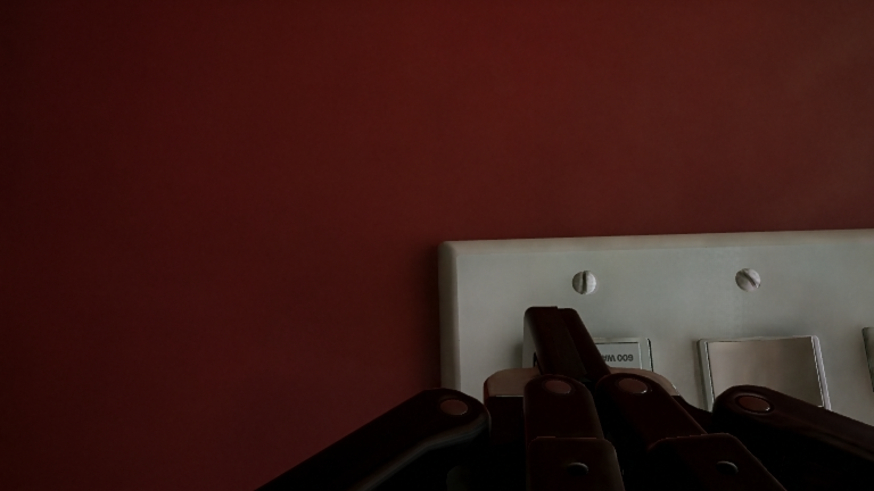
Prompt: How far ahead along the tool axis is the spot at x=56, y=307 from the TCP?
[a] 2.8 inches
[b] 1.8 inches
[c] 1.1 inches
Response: b

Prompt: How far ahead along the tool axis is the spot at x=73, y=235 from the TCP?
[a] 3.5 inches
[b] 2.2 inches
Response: b

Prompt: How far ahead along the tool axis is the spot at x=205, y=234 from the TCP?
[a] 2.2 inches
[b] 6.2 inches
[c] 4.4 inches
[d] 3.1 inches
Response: a

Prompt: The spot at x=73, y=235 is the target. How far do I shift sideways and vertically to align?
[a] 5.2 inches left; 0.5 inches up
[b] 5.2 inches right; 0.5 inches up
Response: a

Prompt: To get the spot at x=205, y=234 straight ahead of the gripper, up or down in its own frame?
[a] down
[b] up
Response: b

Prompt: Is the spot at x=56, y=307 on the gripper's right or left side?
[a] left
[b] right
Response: a

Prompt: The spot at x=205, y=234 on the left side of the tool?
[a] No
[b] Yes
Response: b

